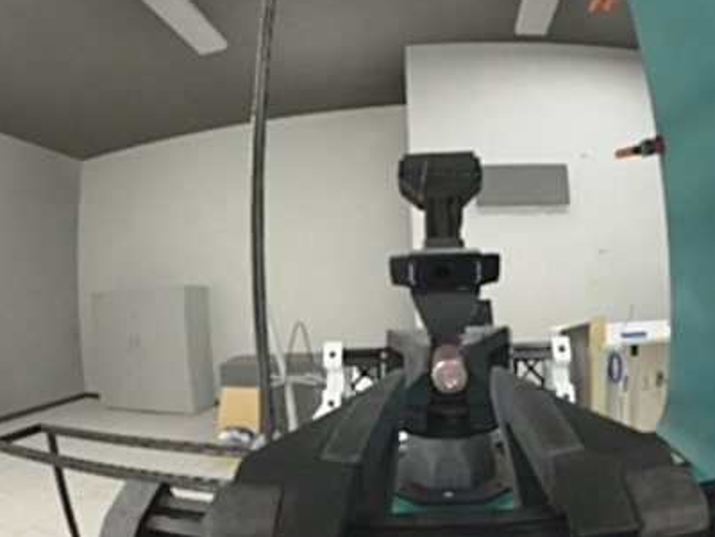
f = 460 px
Input: Estimate the camera's range to pixel 363,534. Measure in centimeters. A rough figure will do.
Output: 8 cm
Input: How far away does the metal cylinder at 451,364 sit from the point where this was shot (centimeters)? A rough figure will do.
Output: 15 cm
Input: Camera distance of pixel 687,6 (centimeters)? A rough figure will do.
Output: 49 cm
Input: distance pixel 671,505 and the metal cylinder at 451,364
Measure in centimeters. A rough figure will do.
Output: 10 cm
Input: Can you tell how far pixel 213,487 is from the camera (centimeters)? A rough figure will do.
Output: 63 cm
